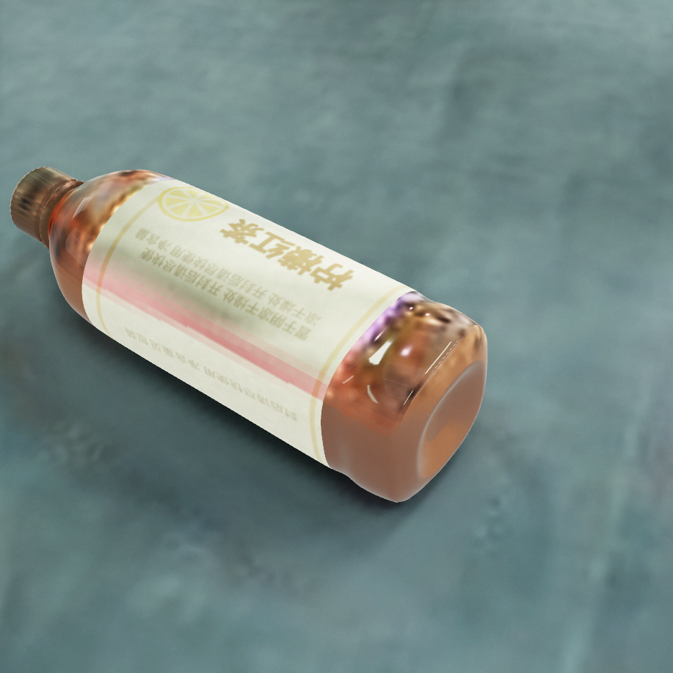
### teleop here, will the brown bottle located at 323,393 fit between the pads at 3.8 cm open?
no

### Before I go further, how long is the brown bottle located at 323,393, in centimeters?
around 16.7 cm

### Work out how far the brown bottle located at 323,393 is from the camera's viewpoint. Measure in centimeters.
33.4 cm from the camera.

